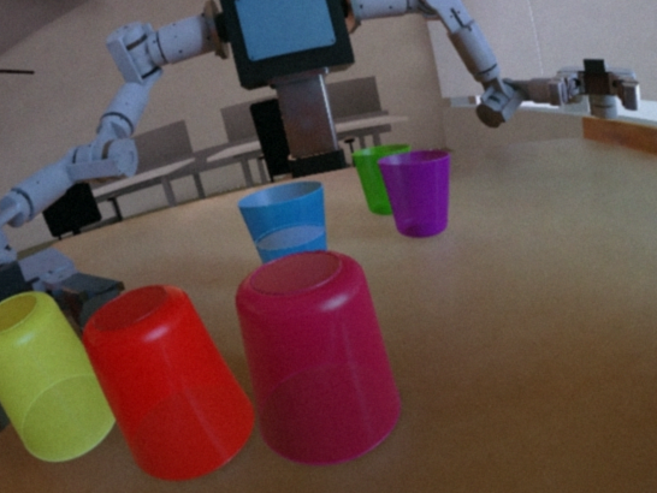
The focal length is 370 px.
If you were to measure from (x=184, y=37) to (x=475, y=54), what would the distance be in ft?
2.456

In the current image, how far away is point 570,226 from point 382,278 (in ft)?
0.742

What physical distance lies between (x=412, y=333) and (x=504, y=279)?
10.1 centimetres

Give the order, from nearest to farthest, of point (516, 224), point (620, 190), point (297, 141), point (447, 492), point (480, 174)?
point (447, 492) < point (516, 224) < point (620, 190) < point (480, 174) < point (297, 141)

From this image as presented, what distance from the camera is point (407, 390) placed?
0.620 feet

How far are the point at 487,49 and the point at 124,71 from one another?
954 millimetres

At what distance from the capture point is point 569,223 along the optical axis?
0.350 metres

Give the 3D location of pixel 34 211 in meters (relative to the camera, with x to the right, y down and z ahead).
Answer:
(-0.510, -0.071, 0.492)

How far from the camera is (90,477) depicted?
14.5 centimetres

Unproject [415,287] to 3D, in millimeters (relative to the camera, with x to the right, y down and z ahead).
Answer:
(71, 33, 292)

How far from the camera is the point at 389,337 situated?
0.238m

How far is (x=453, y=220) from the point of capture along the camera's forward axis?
0.418m

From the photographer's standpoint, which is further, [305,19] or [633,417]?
[305,19]

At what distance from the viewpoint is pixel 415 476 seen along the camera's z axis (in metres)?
0.136

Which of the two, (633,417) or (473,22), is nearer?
(633,417)

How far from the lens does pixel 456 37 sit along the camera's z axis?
0.821m

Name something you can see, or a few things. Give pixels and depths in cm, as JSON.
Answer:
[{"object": "pink plastic cup", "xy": [327, 346], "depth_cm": 13.6}, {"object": "purple plastic cup", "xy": [413, 200], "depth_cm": 35.9}, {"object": "yellow plastic cup", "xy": [37, 348], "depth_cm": 13.5}, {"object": "red plastic cup", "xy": [148, 333], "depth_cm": 13.4}]

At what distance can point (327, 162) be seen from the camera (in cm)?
90.3
